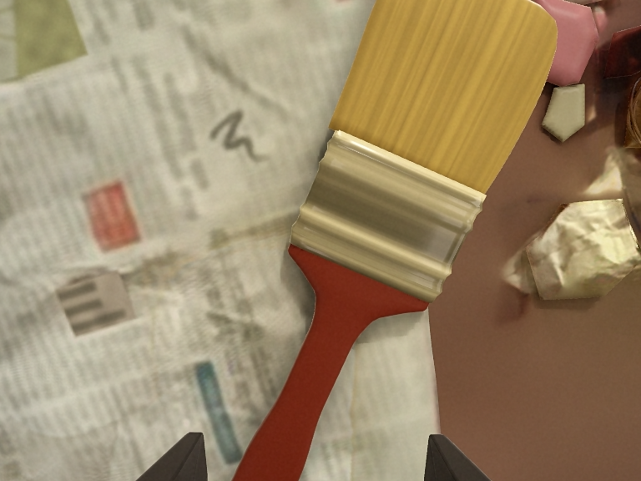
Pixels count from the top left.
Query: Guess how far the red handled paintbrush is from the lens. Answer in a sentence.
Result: The camera is 158 mm from the red handled paintbrush.
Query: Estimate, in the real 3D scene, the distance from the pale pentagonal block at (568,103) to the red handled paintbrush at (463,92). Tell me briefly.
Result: roughly 838 mm
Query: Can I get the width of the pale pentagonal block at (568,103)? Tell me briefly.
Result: Just about 64 mm.
